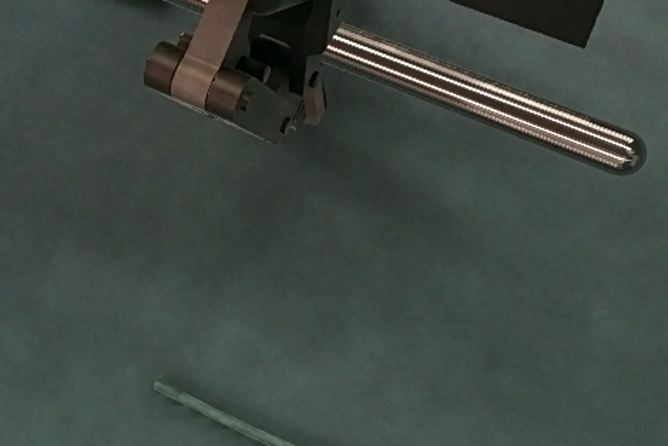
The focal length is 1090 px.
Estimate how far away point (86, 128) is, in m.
0.384
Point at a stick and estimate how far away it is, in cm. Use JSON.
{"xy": [506, 101], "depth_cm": 34.3}
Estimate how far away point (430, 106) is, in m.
0.364
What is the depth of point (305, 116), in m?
0.346
